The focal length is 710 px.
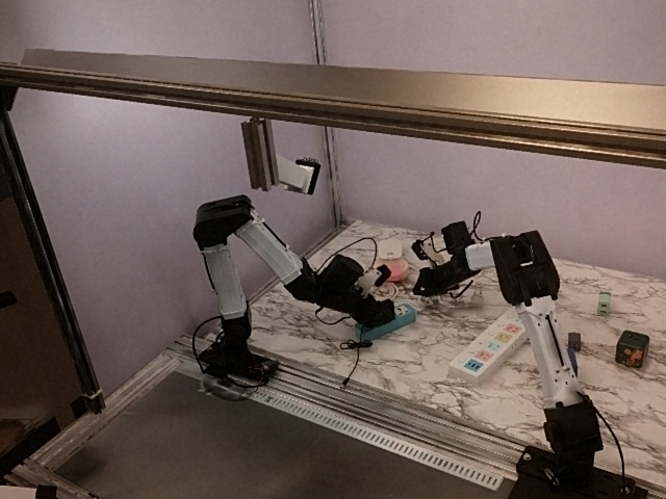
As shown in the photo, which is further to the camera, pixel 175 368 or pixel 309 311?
pixel 309 311

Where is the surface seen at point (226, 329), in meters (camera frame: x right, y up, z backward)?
(-0.243, -0.181, -1.620)

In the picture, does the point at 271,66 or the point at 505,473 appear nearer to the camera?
the point at 271,66

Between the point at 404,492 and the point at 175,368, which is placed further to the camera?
the point at 175,368

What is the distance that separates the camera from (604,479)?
128.0cm

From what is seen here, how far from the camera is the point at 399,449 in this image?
4.669 ft

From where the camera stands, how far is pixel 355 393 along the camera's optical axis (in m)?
1.582

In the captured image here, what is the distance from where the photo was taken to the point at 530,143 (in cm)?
74.5

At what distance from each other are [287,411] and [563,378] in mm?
601

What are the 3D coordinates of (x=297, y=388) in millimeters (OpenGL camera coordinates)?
(-82, -316, -1618)

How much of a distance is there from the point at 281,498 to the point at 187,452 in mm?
247

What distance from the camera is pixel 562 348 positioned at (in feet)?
4.160

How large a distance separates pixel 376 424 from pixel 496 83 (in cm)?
87.6

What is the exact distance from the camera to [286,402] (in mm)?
1579

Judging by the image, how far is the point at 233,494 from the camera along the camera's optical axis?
1365mm

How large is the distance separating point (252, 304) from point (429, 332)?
541mm

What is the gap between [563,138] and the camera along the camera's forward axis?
2.372 ft
